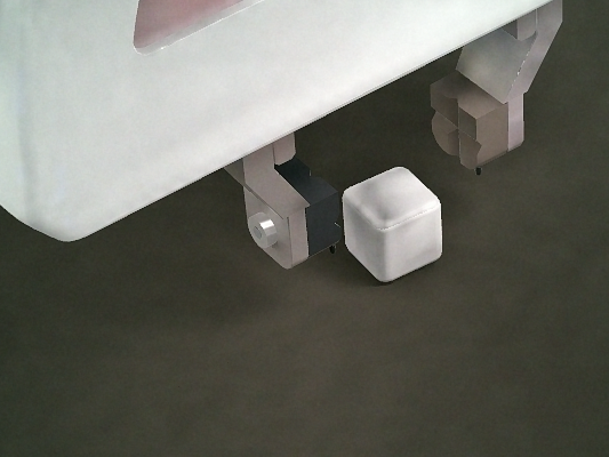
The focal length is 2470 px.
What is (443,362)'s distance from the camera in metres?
0.569

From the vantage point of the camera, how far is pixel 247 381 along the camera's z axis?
1.866 feet

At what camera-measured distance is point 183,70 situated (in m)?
0.501

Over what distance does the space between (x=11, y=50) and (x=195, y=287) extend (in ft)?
0.426

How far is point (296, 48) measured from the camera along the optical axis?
51.8 centimetres

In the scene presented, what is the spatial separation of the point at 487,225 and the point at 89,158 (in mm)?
139

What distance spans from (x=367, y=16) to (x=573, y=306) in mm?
98

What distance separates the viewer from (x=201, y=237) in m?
0.608

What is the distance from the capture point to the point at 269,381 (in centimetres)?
56.8

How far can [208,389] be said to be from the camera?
56.7 centimetres

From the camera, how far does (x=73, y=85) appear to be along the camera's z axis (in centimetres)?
48.5

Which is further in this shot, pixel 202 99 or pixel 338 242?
pixel 338 242

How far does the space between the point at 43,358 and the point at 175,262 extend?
0.143 ft

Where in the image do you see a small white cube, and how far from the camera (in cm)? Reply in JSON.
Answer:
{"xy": [382, 231], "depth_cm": 57.9}

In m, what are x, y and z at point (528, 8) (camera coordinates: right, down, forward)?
(0.051, -0.050, 0.557)

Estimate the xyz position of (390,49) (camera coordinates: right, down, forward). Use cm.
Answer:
(1.9, -3.9, 53.5)

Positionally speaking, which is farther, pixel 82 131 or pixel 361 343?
pixel 361 343

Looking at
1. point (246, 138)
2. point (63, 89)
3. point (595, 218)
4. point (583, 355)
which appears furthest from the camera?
point (595, 218)
